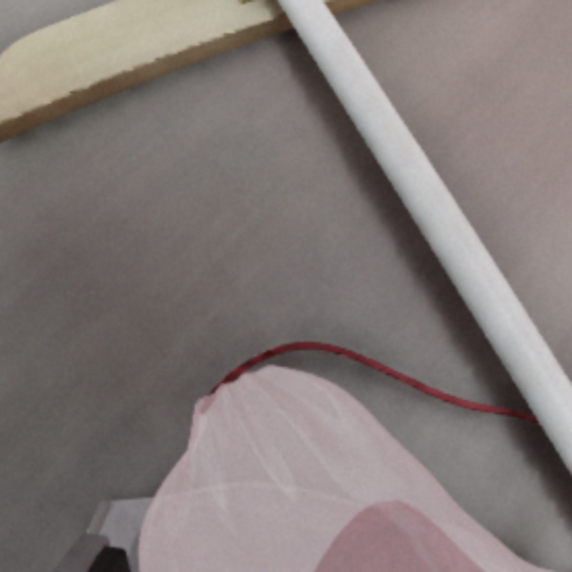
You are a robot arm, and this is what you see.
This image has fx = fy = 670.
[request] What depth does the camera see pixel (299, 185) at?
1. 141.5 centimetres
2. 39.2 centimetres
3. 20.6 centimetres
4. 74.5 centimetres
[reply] 3
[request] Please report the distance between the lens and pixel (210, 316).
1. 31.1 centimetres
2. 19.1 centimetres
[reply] 2
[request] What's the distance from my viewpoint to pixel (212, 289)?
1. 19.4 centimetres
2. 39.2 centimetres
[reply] 1
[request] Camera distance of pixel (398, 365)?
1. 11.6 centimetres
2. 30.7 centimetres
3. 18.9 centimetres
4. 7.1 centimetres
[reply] 3
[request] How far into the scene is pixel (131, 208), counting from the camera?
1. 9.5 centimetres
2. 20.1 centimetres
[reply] 2
